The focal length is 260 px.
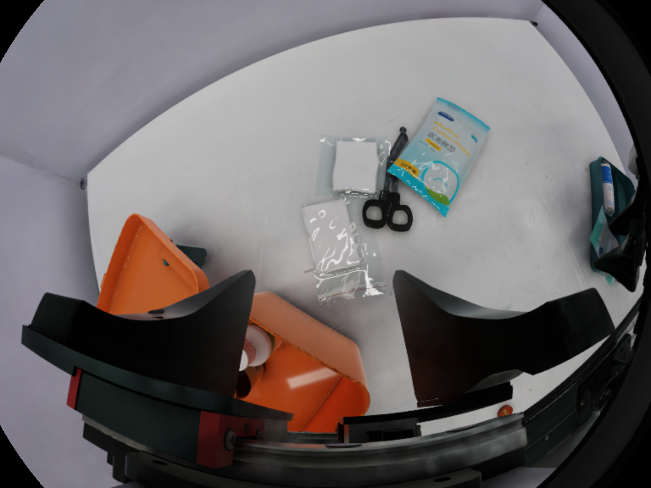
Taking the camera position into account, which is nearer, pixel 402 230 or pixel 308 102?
pixel 402 230

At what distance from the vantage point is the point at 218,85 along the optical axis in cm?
35.2

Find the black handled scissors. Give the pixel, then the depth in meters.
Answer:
[392, 196], 0.302 meters

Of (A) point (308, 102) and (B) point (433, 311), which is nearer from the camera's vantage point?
(B) point (433, 311)

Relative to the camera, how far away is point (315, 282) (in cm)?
30.9

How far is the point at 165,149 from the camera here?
35.0 centimetres

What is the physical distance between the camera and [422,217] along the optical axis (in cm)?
30.4

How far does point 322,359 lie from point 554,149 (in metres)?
0.476

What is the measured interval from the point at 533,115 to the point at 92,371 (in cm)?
53.8

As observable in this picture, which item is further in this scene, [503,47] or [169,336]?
[503,47]

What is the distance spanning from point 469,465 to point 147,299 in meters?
0.314

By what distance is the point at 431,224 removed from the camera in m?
0.302

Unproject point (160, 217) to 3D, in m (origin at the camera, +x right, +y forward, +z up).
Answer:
(-0.254, 0.339, 0.041)

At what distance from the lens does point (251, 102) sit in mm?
341

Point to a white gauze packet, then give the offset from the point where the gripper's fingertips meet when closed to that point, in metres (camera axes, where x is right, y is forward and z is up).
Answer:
(351, 158), offset (0.034, 0.162, 0.119)

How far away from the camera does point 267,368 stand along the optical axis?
0.302 meters

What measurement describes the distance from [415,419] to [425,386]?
0.040m

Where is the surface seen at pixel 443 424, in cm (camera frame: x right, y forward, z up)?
(16.8, 27.4, -25.5)

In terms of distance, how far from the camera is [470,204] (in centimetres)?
29.9
